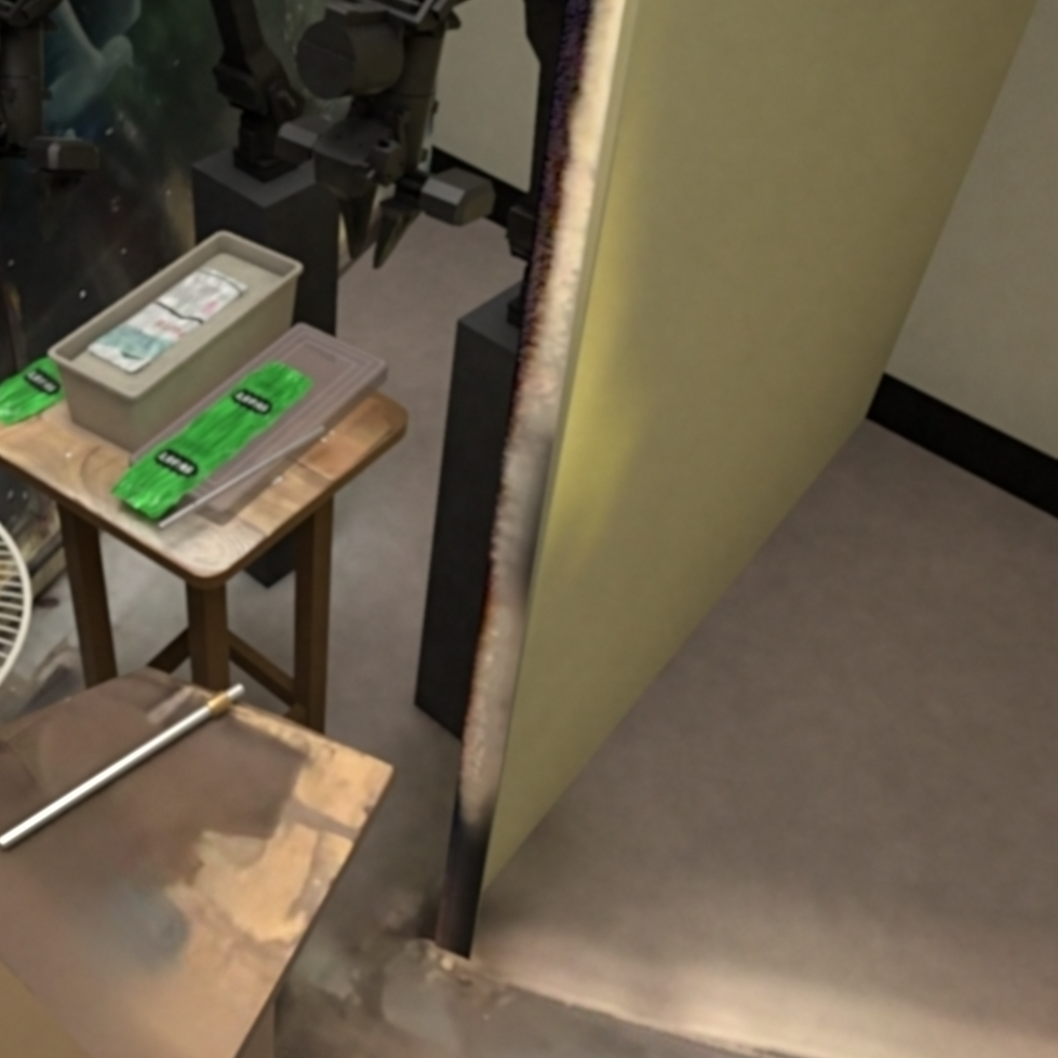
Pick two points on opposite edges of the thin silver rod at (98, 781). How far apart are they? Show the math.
True span ≈ 18.8 cm
Edge pixels: (1, 846), (242, 687)
Span in the image = √((242 − 1)² + (846 − 687)²) = 289 px
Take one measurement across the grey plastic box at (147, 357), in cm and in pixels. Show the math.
True span ≈ 28.8 cm
Edge pixels: (70, 418), (279, 255)
Span in the image = √((279 − 70)² + (418 − 255)²) = 265 px
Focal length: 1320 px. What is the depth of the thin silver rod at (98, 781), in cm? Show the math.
Distance = focal length × true span ÷ span in the image = 1320 × 18.8 ÷ 289 = 85.9 cm
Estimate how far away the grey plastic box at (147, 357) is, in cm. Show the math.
Distance = focal length × true span ÷ span in the image = 1320 × 28.8 ÷ 265 = 143.5 cm
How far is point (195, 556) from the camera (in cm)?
121.2
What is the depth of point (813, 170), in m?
1.406
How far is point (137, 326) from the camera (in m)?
1.334
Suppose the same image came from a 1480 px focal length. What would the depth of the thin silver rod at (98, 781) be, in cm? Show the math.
Distance = focal length × true span ÷ span in the image = 1480 × 18.8 ÷ 289 = 96.3 cm
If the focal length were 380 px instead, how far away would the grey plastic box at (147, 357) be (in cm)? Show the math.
Distance = focal length × true span ÷ span in the image = 380 × 28.8 ÷ 265 = 41.3 cm
